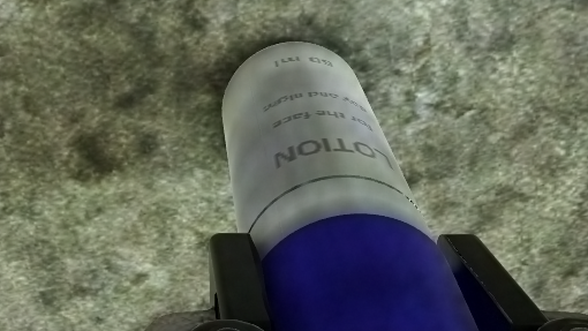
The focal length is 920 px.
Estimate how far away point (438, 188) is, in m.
0.249
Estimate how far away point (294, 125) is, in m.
0.185
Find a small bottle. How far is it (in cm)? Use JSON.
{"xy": [308, 138], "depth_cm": 17.9}
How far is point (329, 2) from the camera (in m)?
0.224
